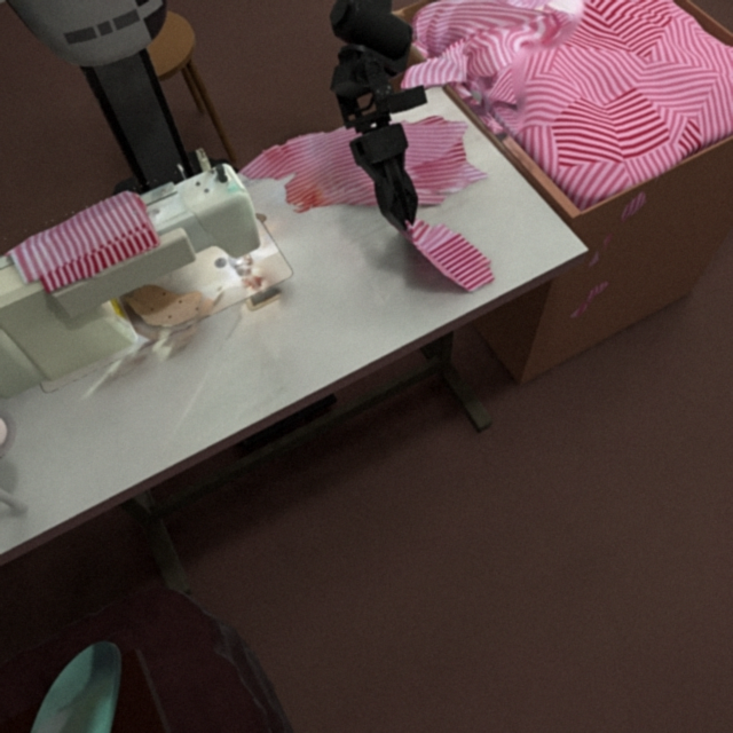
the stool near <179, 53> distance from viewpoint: 2.1 meters
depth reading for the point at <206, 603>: 1.8 meters
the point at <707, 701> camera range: 1.7 meters
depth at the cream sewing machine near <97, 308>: 1.2 meters
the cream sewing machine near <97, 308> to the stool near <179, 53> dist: 1.3 meters
